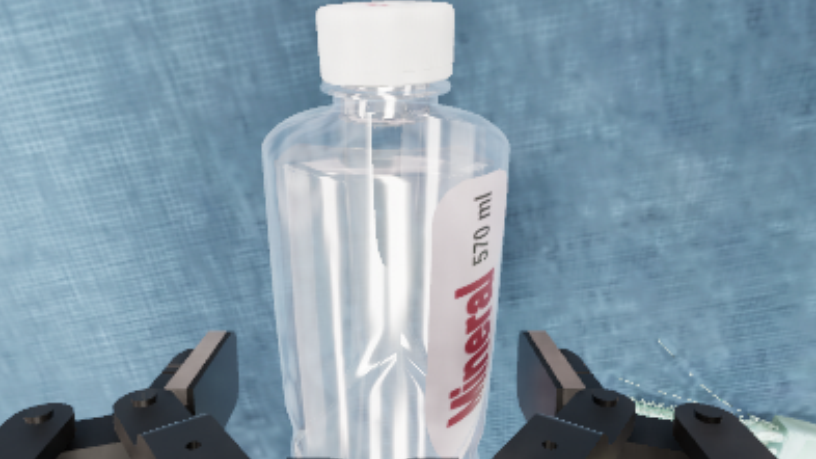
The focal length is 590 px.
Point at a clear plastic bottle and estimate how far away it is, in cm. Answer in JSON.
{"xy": [428, 229], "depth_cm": 12.8}
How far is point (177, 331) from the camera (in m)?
0.209
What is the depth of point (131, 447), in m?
0.109
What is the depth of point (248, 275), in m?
0.201
